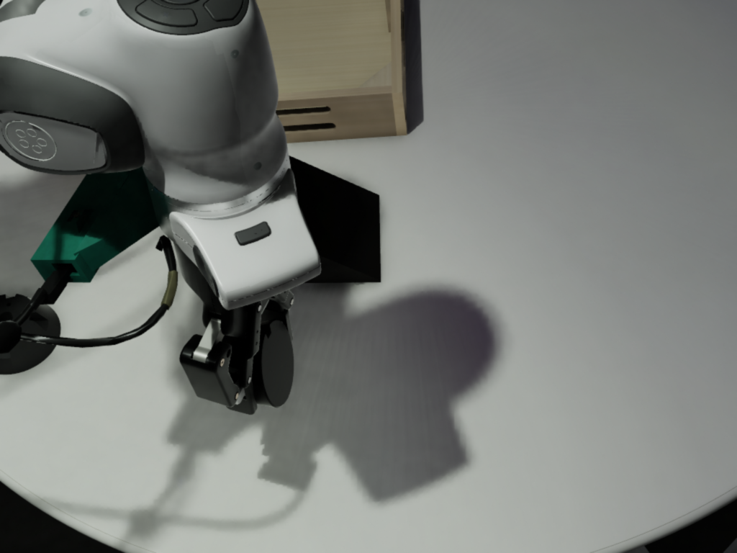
- What depth would a depth sensor at the camera report for the spot at (389, 418)? Measure in m.
- 1.21 meters
- I want to know how far the spot at (43, 499) is from the camera. Measure in m.
- 1.20 meters
- which one is more distant the spot at (571, 461) or the spot at (41, 59)
- The spot at (571, 461)
- How far away from the viewer does the spot at (474, 190) sit? Measure in m.
- 1.34 meters
